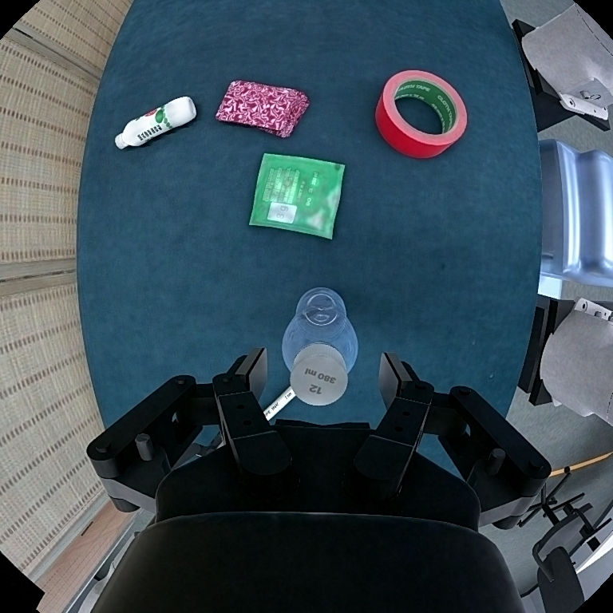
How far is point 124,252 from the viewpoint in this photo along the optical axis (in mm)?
329

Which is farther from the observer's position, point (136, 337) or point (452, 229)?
point (136, 337)

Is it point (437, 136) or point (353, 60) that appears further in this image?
point (353, 60)

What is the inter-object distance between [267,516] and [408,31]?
1.611 feet

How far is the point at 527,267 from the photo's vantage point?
0.987ft

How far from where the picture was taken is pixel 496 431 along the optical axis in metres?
0.071

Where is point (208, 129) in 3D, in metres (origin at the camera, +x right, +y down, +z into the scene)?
(-0.124, -0.224, 0.291)

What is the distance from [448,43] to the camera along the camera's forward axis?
0.239m

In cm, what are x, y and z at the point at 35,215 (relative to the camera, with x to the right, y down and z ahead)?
(-48.0, -16.1, 31.0)

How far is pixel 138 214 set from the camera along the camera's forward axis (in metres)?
0.317

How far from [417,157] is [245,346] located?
12.41 inches

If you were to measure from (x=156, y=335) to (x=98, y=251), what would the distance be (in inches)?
6.27

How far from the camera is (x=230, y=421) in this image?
7.4 cm

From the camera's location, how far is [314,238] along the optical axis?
313 millimetres

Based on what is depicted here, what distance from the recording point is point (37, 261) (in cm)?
32.5

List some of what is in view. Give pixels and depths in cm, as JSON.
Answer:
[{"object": "white marker pen", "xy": [274, 410], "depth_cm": 34.5}, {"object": "red tape roll", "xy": [425, 92], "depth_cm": 24.6}, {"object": "clear bottle", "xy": [322, 303], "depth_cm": 22.5}, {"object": "green packet", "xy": [277, 197], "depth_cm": 29.8}, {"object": "small white bottle", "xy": [172, 116], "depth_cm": 25.9}]

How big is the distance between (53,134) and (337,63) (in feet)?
1.735

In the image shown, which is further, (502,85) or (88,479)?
(88,479)
